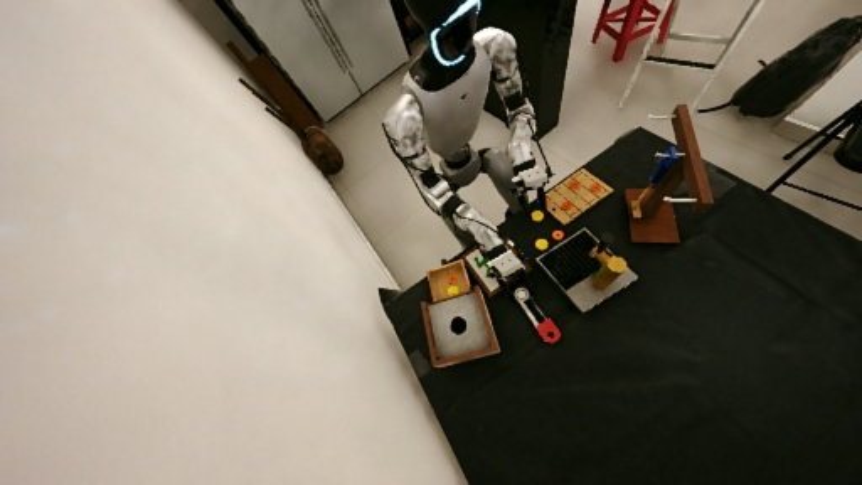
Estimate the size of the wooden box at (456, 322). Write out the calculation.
Actual size ≈ 26.0 cm
Endpoints: (441, 259), (466, 360)
Apparent size = √((466 - 441)² + (360 - 259)²) = 104 px
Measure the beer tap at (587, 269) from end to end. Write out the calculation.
Actual size ≈ 15.8 cm
Endpoints: (568, 239), (605, 298)
Apparent size = √((605 - 568)² + (298 - 239)²) = 70 px
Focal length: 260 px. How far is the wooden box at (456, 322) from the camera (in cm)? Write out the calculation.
Distance = focal length × actual size / apparent size = 260 × 26.0 / 104 = 65.0 cm
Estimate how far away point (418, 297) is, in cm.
74.0
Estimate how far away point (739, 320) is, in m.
0.517
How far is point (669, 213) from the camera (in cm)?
62.5
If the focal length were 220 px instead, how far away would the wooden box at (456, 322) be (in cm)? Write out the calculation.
Distance = focal length × actual size / apparent size = 220 × 26.0 / 104 = 55.0 cm
